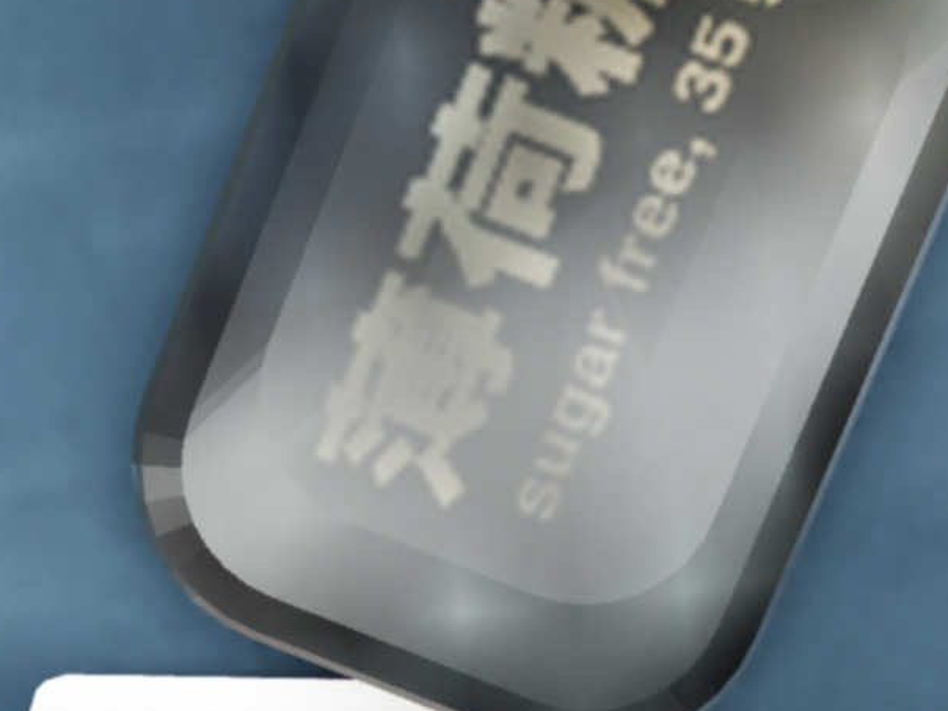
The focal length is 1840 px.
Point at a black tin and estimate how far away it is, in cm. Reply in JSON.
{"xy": [492, 306], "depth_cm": 13.0}
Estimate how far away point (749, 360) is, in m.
0.130
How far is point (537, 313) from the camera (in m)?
0.130
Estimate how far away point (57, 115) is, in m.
0.156
